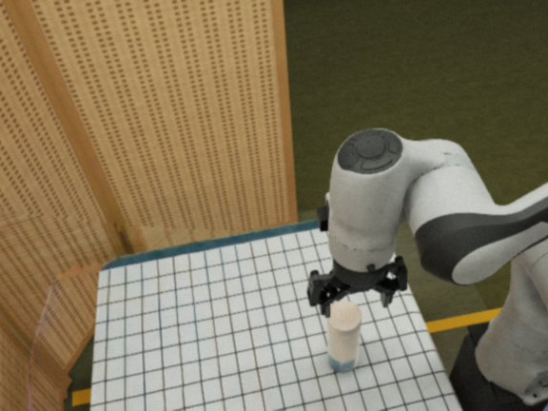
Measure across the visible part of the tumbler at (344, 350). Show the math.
Actual span ≈ 6.0 cm
Opposite edges: (327, 349), (358, 351)
Span in the image = √((358 − 327)² + (351 − 349)²) = 31 px
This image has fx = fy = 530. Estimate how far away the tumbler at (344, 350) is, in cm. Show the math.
Distance = focal length × actual span / span in the image = 530 × 6.0 / 31 = 102.6 cm
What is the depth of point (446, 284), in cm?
205.1
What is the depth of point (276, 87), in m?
1.714
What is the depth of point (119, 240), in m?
1.963
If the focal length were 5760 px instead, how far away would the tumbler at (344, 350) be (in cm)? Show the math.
Distance = focal length × actual span / span in the image = 5760 × 6.0 / 31 = 1114.8 cm
